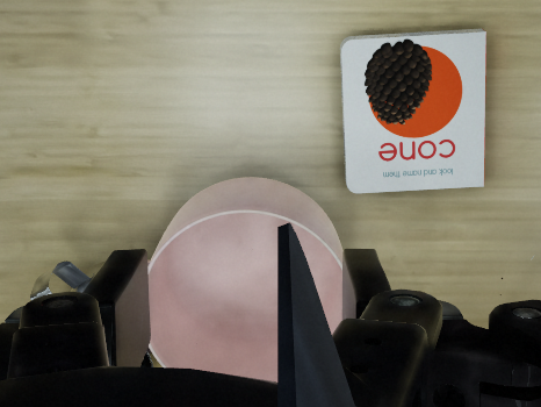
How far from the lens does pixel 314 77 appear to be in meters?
0.534

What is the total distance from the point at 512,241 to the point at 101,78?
11.52 inches

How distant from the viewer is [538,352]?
0.396 feet

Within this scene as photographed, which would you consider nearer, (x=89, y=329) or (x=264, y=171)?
(x=89, y=329)

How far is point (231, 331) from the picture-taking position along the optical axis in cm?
57.8

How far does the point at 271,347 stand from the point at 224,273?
0.058 meters

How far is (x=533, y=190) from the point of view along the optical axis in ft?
1.827

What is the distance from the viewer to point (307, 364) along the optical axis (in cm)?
2.6

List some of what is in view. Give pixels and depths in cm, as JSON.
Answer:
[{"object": "white book", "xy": [394, 141], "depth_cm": 53.3}]

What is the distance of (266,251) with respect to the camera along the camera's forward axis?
57.2cm

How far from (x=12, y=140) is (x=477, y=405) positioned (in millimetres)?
474

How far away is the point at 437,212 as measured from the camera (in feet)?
1.849

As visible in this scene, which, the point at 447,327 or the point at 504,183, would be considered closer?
the point at 447,327

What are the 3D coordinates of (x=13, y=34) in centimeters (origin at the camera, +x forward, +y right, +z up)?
(52.9, -16.1, 10.6)

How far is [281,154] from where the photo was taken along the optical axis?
1.811ft

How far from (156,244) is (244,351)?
0.093 m

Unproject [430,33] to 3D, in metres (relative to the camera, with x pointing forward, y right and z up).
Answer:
(0.516, 0.098, 0.105)

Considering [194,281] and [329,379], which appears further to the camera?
[194,281]
